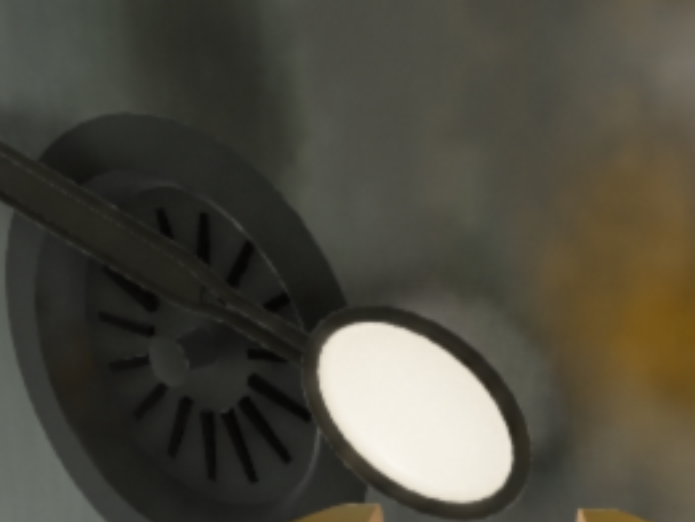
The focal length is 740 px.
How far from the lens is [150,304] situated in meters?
0.19

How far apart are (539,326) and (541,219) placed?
1.8cm

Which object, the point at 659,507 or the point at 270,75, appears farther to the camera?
the point at 270,75

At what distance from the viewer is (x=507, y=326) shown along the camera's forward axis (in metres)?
0.12

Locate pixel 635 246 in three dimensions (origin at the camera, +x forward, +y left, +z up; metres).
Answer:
(0.101, -0.042, 0.002)

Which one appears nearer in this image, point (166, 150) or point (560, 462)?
point (560, 462)

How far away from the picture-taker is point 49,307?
199mm

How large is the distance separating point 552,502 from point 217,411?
0.302ft

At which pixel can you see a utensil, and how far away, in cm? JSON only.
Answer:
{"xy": [374, 360], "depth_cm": 13.2}

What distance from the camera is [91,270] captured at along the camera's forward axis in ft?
0.65

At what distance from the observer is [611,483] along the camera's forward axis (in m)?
0.11

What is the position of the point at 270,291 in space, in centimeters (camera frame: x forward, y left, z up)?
(16.4, 1.6, -0.6)

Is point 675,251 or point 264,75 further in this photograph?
point 264,75

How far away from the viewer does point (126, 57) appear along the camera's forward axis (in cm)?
15.4

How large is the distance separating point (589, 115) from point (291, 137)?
5.7 cm

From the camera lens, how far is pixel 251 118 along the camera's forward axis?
5.51 inches

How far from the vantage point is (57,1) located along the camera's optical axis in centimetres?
16.1

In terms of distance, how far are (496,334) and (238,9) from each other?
0.238 feet
